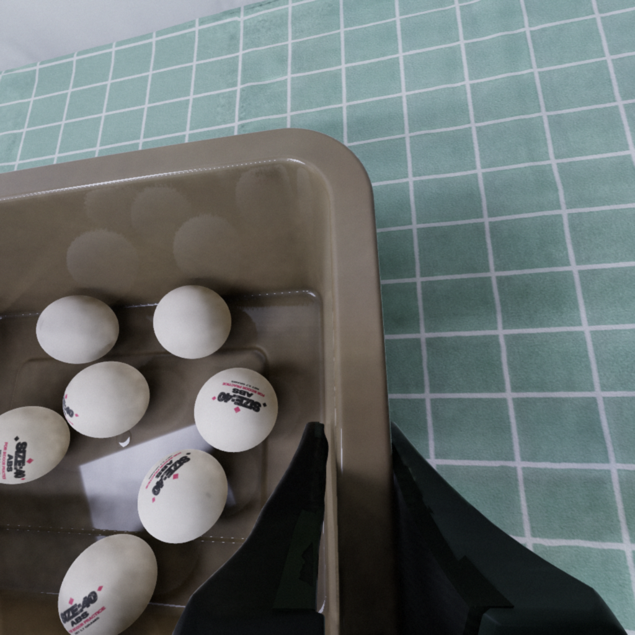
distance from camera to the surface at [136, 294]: 22 cm
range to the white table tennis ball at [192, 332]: 17 cm
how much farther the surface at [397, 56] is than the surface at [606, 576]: 11 cm
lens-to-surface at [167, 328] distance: 17 cm
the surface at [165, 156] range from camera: 14 cm
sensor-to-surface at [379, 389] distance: 10 cm
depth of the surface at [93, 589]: 15 cm
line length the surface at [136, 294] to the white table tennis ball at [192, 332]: 7 cm
